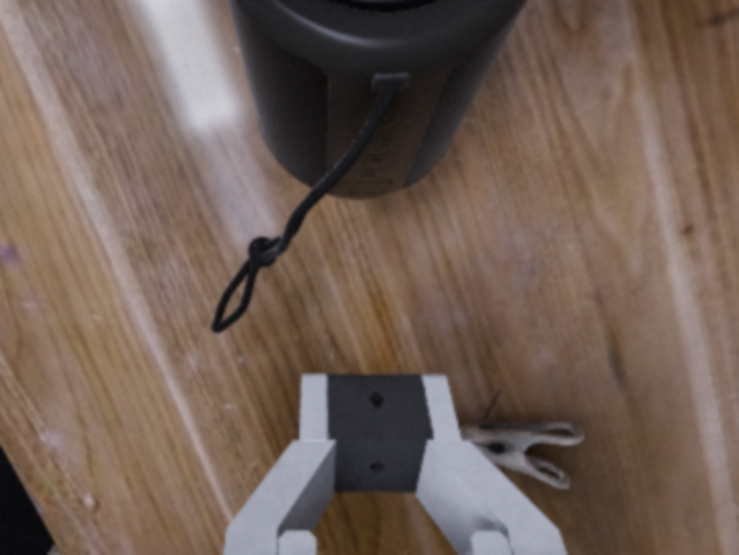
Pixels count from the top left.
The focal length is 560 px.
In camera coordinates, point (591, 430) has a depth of 0.343 m.
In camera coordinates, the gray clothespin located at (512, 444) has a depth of 0.323 m.
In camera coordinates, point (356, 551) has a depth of 0.352 m.
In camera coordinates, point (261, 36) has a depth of 0.129 m.
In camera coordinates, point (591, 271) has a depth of 0.317 m.
